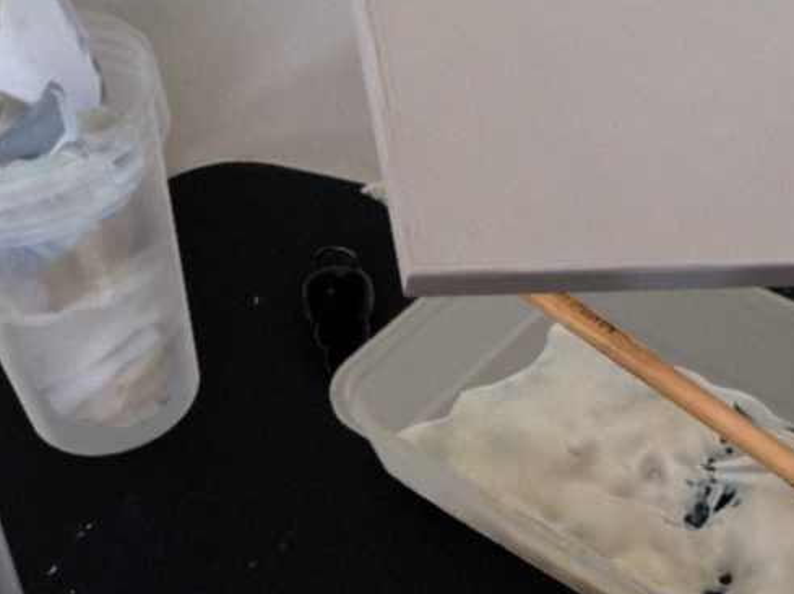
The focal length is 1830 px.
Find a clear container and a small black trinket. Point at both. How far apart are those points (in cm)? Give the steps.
Clear container: at (111, 279), depth ≈ 57.7 cm
Small black trinket: at (346, 289), depth ≈ 64.4 cm
Gap in the image plane ≈ 8.1 cm
Depth gap = 64.4 − 57.7 = 6.7 cm
Straight-line distance = √(gap in the image plane² + depth gap²) = √(8.1² + 6.7²) = 10.5 cm
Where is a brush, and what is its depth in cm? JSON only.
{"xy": [627, 352], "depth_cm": 55.5}
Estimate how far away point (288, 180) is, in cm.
72.9
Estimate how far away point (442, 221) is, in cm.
33.3
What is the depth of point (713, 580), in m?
0.530
